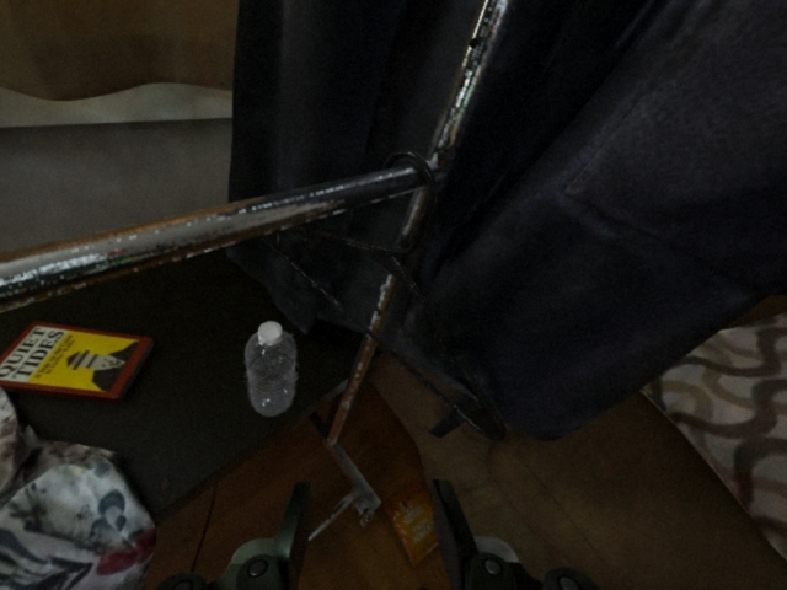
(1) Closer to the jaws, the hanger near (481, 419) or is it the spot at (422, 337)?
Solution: The hanger near (481, 419) is the nearer one.
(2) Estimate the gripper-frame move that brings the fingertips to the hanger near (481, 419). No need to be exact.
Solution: Go 12 cm to the right, 6 cm down and 20 cm forward.
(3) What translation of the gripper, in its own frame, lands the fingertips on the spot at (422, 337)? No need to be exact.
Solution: The TCP reaches the spot at (422, 337) after a tool-frame translation of 7 cm to the right, 2 cm up and 28 cm forward.
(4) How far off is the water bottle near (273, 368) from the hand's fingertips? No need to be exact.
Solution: Estimated at 27 cm.
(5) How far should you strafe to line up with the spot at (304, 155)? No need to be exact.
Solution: Should be 8 cm to the left.
